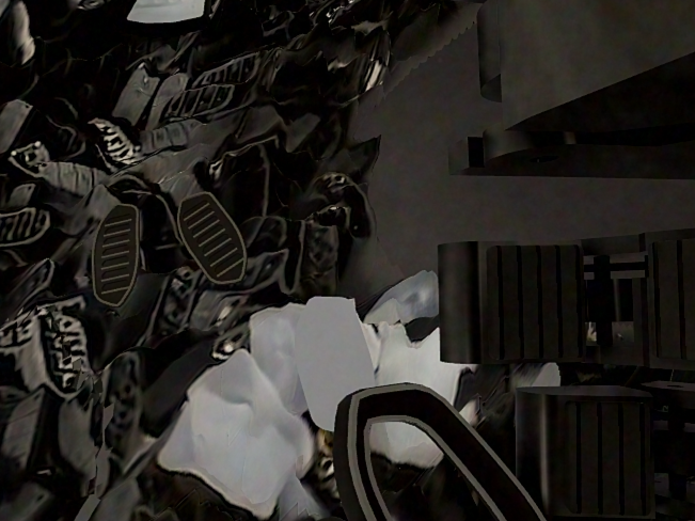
Kindly provide the distance between point (49, 346) and point (373, 81).
Options: 57 mm | 207 mm | 108 mm
=> 207 mm
how far away is point (373, 81) from the camera in this shot
Options: 313 mm | 168 mm
=> 313 mm
What depth would a depth sensor at the camera report for point (391, 80)?
Options: 571 mm | 312 mm | 1045 mm | 170 mm
=> 312 mm
